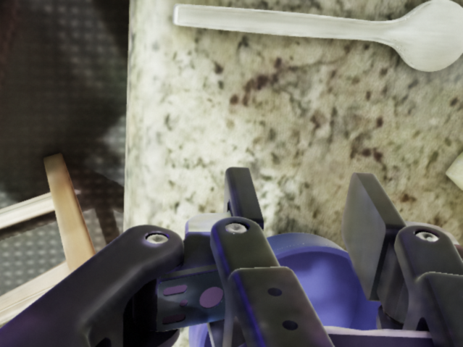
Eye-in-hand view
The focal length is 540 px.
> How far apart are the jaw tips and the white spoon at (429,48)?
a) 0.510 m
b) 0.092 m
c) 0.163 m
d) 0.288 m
c) 0.163 m
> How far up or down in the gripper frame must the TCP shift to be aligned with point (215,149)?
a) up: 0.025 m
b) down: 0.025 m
b) down: 0.025 m
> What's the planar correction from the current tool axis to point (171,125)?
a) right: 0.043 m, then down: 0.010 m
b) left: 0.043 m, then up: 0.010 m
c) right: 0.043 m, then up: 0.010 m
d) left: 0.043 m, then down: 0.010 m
d) left: 0.043 m, then down: 0.010 m
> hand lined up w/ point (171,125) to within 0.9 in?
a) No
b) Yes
a) No
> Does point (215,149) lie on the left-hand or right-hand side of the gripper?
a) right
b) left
b) left
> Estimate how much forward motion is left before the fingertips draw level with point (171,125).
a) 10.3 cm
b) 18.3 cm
a) 10.3 cm
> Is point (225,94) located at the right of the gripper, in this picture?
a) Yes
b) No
b) No
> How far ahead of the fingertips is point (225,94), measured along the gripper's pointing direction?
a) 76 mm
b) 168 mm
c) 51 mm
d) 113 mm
d) 113 mm
